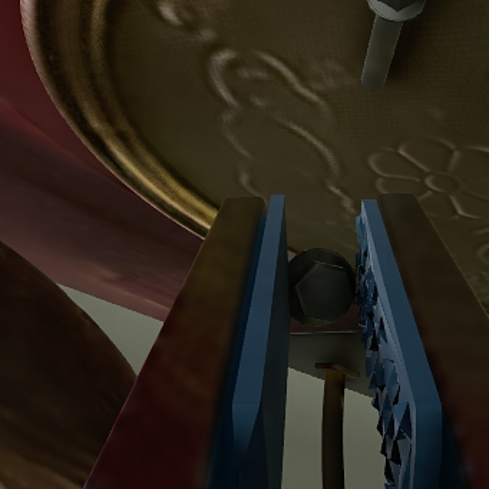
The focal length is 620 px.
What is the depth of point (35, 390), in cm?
23.8
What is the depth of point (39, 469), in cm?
24.5
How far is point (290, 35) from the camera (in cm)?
15.4
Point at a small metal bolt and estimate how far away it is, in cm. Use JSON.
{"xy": [321, 296], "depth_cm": 9.0}
